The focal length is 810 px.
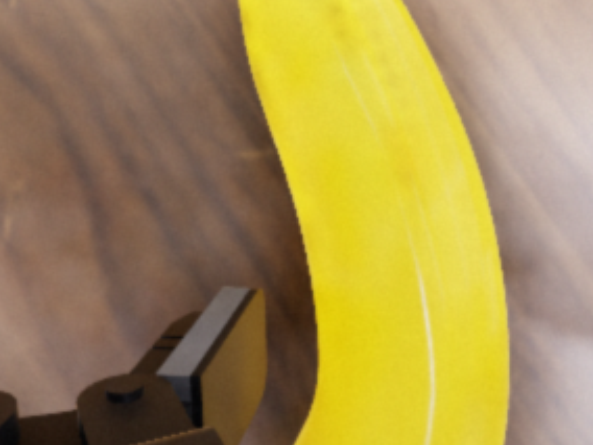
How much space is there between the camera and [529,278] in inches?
6.46

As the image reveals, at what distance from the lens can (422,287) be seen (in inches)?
5.31

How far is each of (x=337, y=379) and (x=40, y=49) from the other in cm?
9.5

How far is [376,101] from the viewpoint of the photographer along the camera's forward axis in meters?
0.137

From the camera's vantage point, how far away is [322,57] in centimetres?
13.8

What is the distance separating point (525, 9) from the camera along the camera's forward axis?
0.162 meters

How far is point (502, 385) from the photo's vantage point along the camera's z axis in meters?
0.144

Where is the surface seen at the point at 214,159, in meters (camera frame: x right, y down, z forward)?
(-0.016, -0.013, 0.175)

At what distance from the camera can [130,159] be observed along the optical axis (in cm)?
17.8

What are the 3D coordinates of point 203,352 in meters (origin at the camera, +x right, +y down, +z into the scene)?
(-0.013, 0.019, 0.126)

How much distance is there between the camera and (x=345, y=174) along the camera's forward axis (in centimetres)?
14.0

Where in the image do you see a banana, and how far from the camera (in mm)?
(368, 251), 138 mm

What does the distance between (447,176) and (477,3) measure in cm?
4.6
